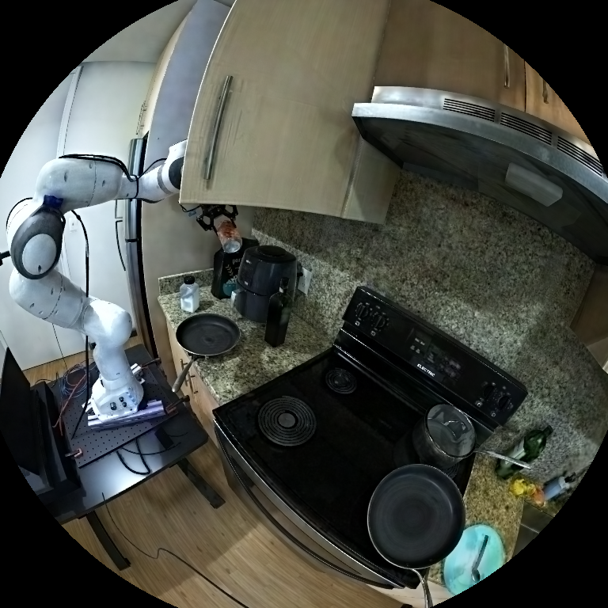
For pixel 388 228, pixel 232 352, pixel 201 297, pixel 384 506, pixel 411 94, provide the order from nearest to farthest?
1. pixel 411 94
2. pixel 384 506
3. pixel 388 228
4. pixel 232 352
5. pixel 201 297

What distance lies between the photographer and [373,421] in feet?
2.144

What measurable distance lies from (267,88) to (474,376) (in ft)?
3.121

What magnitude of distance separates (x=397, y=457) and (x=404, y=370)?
1.053 feet

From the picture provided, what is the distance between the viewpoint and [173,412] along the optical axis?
2.158 ft

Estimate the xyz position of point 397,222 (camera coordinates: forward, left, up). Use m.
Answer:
(0.733, -0.335, 0.295)

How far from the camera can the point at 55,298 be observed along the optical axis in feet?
0.823

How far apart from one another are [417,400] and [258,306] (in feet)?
2.556

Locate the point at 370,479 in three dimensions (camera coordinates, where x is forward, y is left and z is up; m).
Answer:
(0.471, -0.183, -0.479)

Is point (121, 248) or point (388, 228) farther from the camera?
point (121, 248)

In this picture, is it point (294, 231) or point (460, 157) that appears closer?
point (460, 157)

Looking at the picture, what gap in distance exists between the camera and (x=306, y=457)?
1.685ft

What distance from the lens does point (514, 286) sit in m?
0.488

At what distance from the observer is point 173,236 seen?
3.269 ft

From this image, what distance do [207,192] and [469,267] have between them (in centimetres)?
75.7

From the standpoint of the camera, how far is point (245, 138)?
34.7 centimetres

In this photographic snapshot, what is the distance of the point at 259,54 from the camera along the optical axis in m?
0.240
